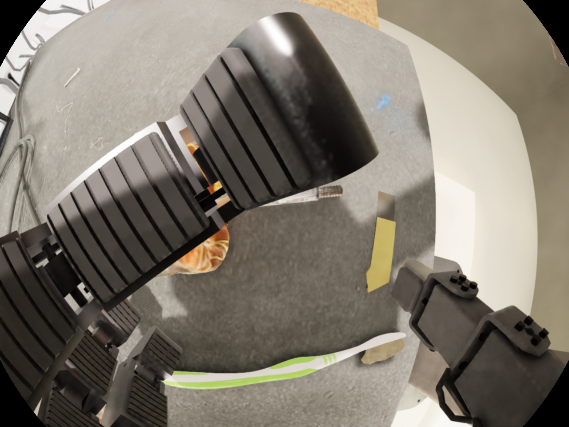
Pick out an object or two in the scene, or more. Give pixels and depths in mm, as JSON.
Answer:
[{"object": "power cord", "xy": [35, 218], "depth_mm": 118}, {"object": "small scraper", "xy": [375, 271], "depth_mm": 151}]

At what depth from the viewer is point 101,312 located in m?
0.078

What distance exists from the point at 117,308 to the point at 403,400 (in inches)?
30.91

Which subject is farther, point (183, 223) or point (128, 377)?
point (128, 377)

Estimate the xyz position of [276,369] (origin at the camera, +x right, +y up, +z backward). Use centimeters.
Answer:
(-0.5, -10.4, -12.1)

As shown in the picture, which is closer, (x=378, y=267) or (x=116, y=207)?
(x=116, y=207)

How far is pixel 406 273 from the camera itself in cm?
9.6

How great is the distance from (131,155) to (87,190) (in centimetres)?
1.1

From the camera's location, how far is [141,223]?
0.032 meters

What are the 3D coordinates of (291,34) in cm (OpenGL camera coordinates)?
(0.1, 2.1, -2.0)

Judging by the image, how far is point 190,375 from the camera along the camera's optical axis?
4.51 inches

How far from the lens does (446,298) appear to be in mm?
69

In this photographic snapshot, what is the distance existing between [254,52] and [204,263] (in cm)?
8.8

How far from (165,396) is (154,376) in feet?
0.055

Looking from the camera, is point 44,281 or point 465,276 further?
point 465,276

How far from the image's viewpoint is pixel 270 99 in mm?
24

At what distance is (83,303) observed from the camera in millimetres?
35

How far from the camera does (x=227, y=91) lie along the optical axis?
0.078ft
